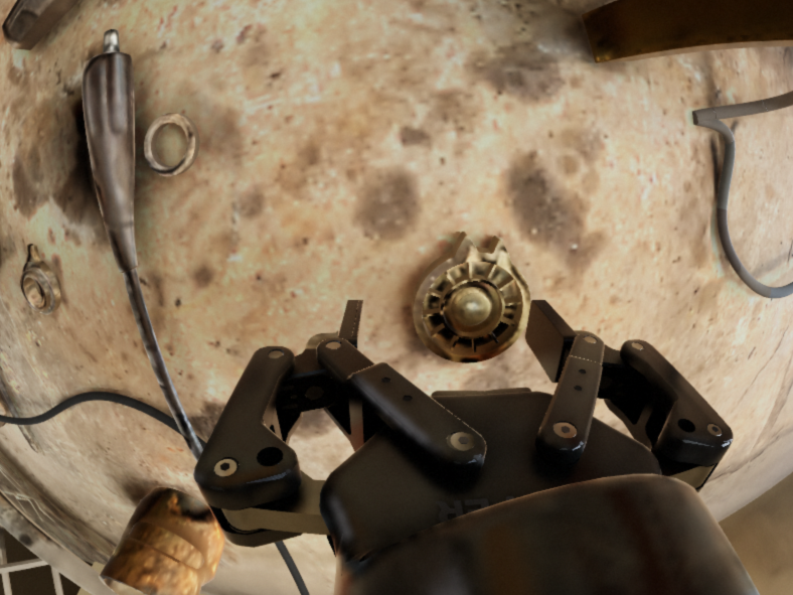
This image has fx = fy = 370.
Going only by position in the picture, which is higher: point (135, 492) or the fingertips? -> The fingertips.
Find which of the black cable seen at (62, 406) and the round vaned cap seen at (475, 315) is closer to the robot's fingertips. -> The round vaned cap.
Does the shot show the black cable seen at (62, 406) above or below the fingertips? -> Below.
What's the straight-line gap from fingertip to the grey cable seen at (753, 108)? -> 24.9 centimetres.
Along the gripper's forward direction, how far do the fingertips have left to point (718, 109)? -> 2.3 centimetres.
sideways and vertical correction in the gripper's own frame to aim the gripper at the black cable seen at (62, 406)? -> 31.7 centimetres left; 10.8 centimetres down.
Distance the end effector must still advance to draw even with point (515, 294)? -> 2.9 centimetres.
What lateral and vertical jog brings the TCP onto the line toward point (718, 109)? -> 18.1 centimetres right; 12.7 centimetres up.
